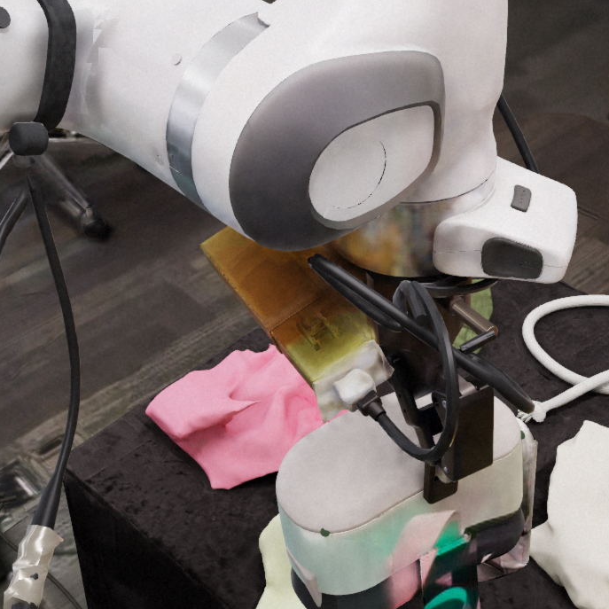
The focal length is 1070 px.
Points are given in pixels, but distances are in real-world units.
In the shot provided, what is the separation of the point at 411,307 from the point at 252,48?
12.5cm

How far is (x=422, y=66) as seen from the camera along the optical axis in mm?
452

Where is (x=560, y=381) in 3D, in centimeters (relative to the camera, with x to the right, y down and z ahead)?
(28.0, 8.4, 117.4)

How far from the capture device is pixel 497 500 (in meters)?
0.687

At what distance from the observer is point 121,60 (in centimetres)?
47.5

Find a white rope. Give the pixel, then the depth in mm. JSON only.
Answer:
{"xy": [583, 384], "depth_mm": 1135}

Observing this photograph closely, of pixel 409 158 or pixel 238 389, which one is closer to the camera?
pixel 409 158

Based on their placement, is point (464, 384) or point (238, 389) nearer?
point (464, 384)

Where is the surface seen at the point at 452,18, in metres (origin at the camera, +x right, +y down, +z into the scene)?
(0.064, -0.124, 0.461)

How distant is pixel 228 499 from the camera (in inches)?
41.80

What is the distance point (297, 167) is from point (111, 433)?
30.00 inches

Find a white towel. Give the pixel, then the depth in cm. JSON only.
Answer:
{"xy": [600, 533], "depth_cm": 94.4}

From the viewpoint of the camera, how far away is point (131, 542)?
1.067 metres

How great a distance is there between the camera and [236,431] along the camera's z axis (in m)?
1.085

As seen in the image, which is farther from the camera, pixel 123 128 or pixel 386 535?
pixel 386 535

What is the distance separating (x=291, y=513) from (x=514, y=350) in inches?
24.19

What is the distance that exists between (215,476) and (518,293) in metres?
0.449

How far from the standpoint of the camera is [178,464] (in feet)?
3.610

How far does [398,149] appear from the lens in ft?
1.486
